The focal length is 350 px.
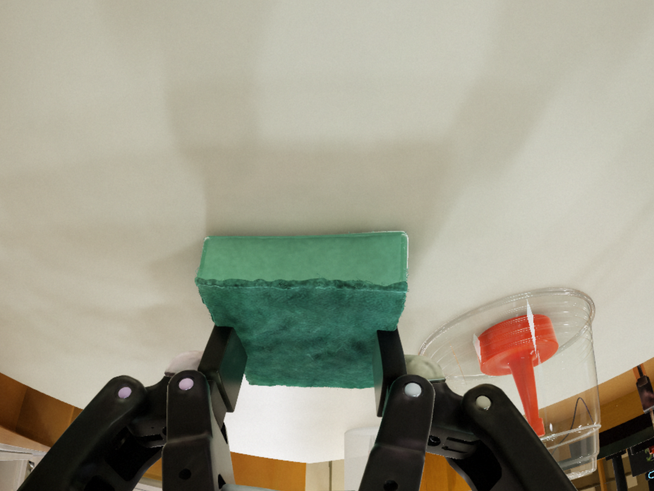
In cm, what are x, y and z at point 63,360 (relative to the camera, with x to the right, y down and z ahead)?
(-21.0, 9.0, 21.5)

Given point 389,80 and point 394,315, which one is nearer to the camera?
point 389,80

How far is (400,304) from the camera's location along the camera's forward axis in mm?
97

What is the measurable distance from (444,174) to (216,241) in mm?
68

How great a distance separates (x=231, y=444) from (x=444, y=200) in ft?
1.490

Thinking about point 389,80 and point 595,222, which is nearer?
point 389,80

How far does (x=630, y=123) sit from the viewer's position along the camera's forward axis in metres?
0.067

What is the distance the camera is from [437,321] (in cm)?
14.4

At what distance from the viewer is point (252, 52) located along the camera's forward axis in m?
0.064

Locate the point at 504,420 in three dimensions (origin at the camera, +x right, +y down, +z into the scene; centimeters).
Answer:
(4.4, 4.4, 7.3)

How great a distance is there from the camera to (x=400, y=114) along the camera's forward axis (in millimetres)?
74

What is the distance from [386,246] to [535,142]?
5.0 centimetres

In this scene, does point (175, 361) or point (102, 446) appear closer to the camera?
point (102, 446)

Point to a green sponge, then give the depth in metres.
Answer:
(292, 297), 0.097 metres

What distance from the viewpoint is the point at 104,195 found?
0.303 ft

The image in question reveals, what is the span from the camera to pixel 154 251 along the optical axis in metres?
0.112

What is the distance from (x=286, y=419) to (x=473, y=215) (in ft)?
0.829

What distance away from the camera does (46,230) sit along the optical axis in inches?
4.09
